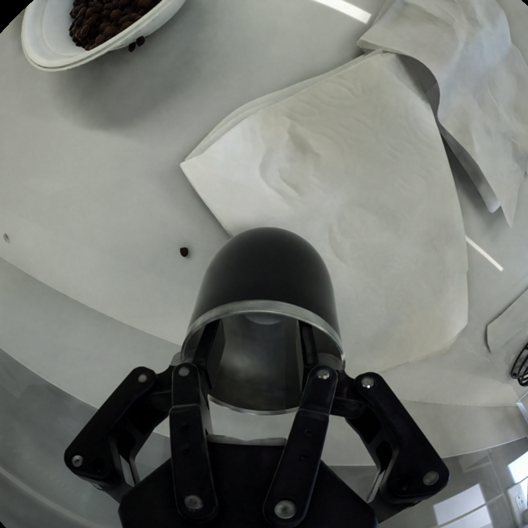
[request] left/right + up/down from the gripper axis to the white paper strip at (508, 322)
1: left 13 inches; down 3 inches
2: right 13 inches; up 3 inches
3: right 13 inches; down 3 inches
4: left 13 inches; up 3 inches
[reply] 3
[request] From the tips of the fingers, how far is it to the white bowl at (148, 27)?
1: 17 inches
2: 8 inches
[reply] 2
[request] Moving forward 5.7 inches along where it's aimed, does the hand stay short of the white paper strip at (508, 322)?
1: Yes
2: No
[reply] 2
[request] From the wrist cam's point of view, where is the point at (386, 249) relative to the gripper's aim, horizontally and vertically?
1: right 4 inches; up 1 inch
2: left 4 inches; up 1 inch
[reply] 1
